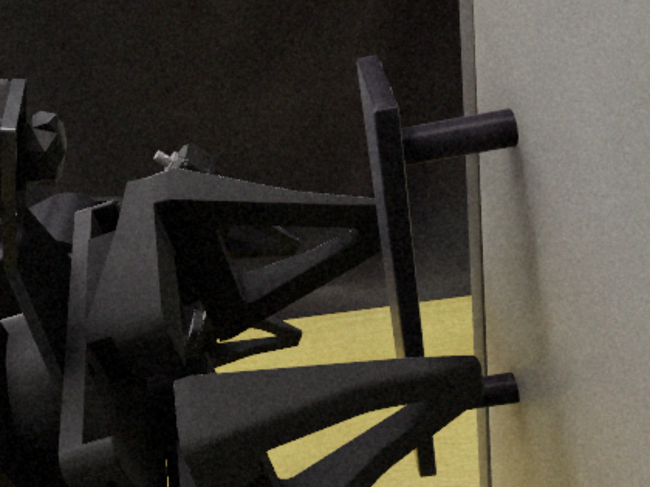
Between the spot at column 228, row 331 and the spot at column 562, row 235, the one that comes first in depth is the spot at column 562, row 235.
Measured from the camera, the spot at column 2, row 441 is 0.189m away.
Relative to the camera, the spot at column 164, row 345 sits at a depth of 0.201m.
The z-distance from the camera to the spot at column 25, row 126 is 0.168m.
